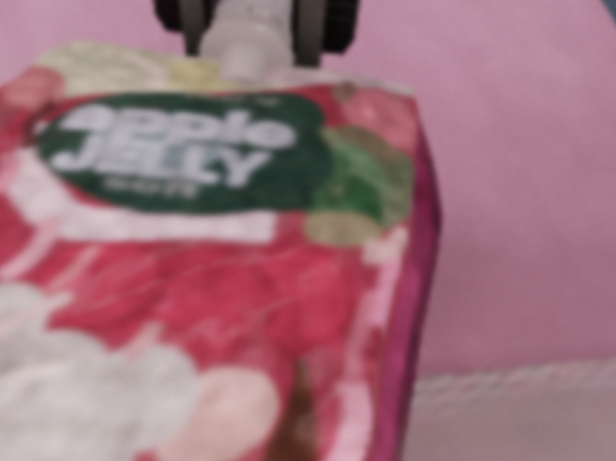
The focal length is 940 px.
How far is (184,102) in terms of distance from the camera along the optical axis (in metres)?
0.182

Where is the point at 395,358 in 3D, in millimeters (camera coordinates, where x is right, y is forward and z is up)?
(15, 161, -22)

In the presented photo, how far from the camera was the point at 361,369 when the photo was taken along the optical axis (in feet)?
0.491

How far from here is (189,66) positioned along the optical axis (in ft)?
0.640

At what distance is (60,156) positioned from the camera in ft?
0.556

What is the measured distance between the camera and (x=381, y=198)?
16.6 cm

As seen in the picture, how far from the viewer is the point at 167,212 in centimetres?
16.0

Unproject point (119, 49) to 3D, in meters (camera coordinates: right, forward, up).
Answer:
(-0.039, 0.198, 0.038)

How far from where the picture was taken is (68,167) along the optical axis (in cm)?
16.8

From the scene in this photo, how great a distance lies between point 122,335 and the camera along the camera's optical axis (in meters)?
0.147

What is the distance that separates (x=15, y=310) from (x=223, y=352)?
35 mm

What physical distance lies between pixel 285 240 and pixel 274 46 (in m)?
0.055

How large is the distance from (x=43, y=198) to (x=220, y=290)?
3.7cm

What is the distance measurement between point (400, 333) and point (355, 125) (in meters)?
0.042
